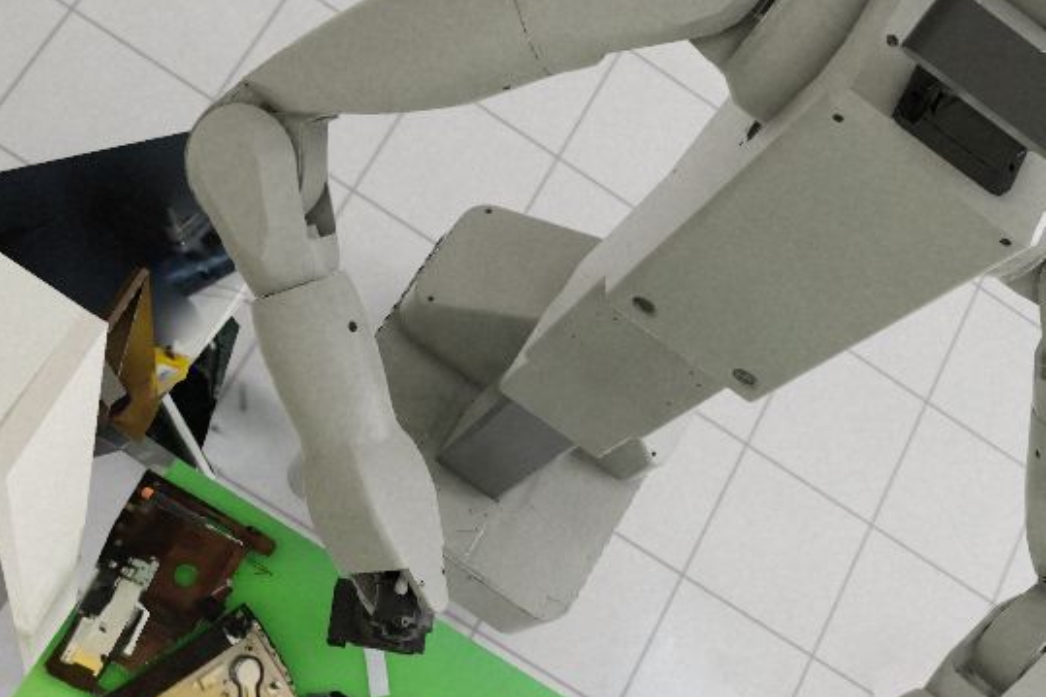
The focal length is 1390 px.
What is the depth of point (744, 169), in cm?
108.0
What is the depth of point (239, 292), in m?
1.90
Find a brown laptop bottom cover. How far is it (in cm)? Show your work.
Pixel: (111, 630)
Endpoints: (121, 669), (211, 506)
Size in pixels = sqrt((211 - 121)**2 + (669 - 506)**2) = 186 px
Actual size ~ 20.9 cm
Depth = focal length * actual size / size in pixels = 1390 * 20.9 / 186 = 156.2 cm
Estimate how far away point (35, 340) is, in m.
0.78
